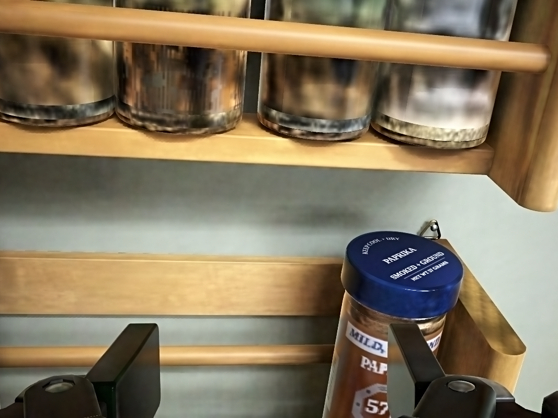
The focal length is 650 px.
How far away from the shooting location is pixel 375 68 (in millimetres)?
232

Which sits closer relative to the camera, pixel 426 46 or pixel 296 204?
pixel 426 46

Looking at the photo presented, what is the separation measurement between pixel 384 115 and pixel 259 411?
0.202 metres

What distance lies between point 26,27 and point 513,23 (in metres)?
0.167

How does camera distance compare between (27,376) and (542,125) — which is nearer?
(542,125)

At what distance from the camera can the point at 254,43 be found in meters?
0.199

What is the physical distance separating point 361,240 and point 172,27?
5.07 inches

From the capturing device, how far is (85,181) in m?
0.298

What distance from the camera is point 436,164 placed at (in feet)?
0.812

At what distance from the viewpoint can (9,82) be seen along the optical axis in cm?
21.2

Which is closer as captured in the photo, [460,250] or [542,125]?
[542,125]

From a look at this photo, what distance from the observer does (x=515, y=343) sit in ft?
0.828

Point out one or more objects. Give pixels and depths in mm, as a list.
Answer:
- wooden spice shelf (123, 292): 316 mm

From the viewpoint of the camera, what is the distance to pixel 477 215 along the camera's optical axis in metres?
0.332

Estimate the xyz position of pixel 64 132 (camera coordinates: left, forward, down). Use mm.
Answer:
(73, 225, -26)

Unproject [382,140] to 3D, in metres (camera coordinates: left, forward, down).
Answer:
(-0.039, 0.244, -0.026)

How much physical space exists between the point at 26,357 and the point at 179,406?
0.091 metres

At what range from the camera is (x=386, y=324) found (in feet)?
0.853
